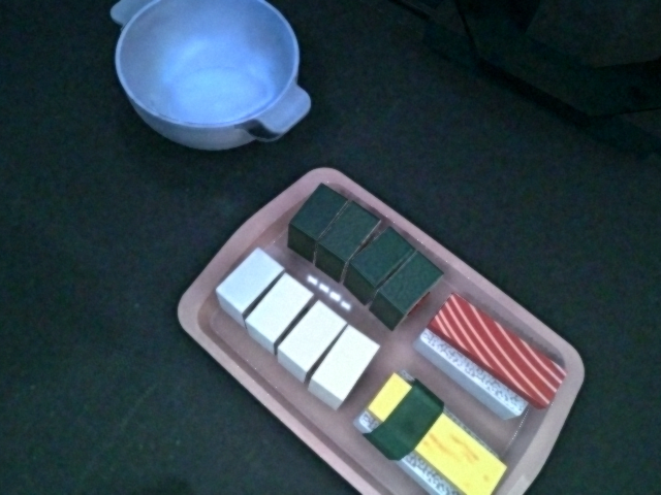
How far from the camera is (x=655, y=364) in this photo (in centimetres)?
35.3

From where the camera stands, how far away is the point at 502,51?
392mm

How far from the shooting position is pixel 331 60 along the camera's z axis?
43.1 cm

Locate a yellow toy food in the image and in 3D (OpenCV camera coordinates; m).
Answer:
[455, 455], at (0.065, 0.108, 0.285)

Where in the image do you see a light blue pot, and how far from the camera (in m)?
[201, 48], 0.410 m

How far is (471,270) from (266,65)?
8.32 inches

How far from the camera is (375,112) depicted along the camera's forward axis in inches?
16.31

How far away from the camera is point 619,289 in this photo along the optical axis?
372mm

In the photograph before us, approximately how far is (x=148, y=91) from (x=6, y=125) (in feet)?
0.344

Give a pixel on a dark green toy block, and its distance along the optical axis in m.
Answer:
(418, 284), 0.318 m

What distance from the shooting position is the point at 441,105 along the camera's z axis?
1.384 ft

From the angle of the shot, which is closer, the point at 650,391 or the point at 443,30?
the point at 650,391

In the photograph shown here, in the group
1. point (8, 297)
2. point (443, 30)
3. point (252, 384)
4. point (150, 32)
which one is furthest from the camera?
point (443, 30)

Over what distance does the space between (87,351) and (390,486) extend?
0.641 feet

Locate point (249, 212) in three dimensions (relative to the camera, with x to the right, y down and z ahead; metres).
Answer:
(-0.056, -0.024, 0.372)

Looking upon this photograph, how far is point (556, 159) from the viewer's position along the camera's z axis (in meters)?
0.410

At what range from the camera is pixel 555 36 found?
1.275ft

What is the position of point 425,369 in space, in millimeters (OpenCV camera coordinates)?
(58, 75, 336)

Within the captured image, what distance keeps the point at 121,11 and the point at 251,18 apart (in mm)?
89

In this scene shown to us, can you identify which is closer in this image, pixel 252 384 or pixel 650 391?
pixel 252 384
